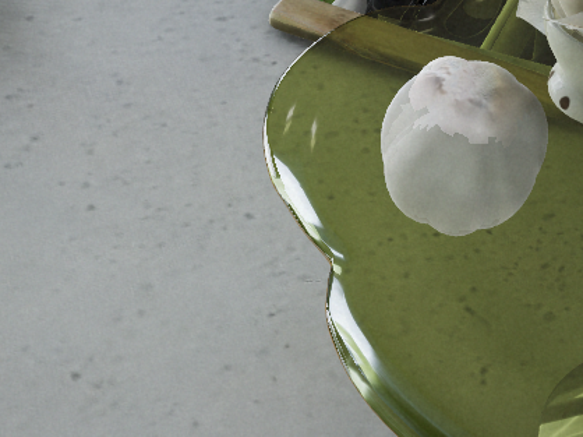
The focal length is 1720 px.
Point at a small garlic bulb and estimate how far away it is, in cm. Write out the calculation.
Pixel: (463, 165)
Edge pixels: (427, 223), (496, 65)
Size in pixels = √((496 − 427)² + (223 − 65)²) = 172 px
Physical size ≈ 4.9 cm
Distance from the camera = focal length × physical size / size in pixels = 1720 × 4.9 / 172 = 49.0 cm
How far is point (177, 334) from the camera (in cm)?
63.2
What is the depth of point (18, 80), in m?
0.754
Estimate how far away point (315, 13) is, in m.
0.785
